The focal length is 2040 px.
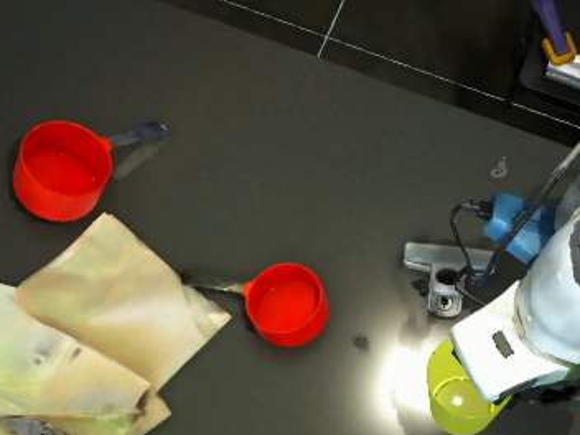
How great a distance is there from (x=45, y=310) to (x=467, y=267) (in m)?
0.491

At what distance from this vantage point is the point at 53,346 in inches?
74.62

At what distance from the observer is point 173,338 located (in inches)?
75.47

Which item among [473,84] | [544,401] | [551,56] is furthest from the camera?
[473,84]

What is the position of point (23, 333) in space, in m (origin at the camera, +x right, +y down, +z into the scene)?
(-0.248, 0.108, 1.906)

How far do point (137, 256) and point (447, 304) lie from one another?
29.9cm

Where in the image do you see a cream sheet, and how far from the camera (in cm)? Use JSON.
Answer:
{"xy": [117, 327], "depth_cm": 191.5}

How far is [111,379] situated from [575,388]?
0.448m

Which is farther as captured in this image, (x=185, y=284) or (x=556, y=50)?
(x=556, y=50)

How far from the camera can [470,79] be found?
10.069 feet

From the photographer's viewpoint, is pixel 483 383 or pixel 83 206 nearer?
pixel 483 383

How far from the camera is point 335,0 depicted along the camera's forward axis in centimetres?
312.3

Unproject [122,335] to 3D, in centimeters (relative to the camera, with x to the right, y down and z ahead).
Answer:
(-15.7, 11.0, 191.3)

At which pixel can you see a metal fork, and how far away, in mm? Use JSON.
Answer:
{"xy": [23, 427], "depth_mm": 1871}

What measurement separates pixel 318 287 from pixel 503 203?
32.5 cm

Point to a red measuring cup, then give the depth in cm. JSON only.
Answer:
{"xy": [284, 287], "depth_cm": 193.7}

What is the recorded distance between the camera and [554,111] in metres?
3.049

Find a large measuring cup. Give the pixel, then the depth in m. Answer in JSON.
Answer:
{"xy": [55, 155], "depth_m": 1.988}

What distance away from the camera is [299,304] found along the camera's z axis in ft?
6.313

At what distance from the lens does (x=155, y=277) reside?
1.939 meters

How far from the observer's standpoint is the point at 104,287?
1933mm
